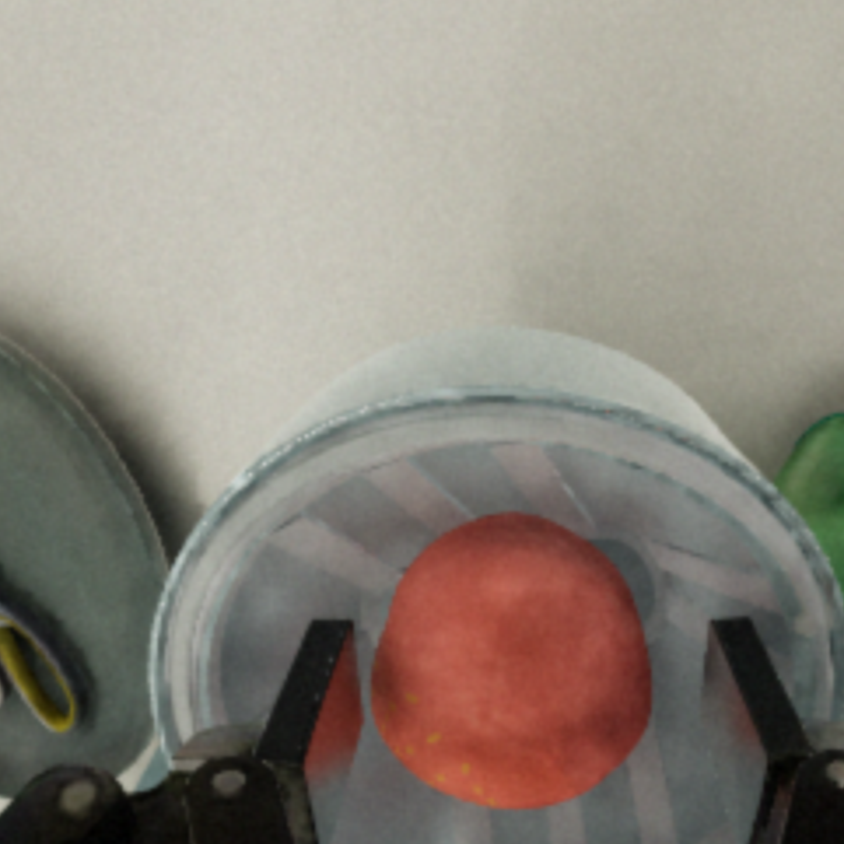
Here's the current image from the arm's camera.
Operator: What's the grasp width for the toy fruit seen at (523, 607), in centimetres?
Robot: approx. 4.7 cm
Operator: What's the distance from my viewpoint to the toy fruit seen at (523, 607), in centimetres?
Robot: approx. 11.7 cm
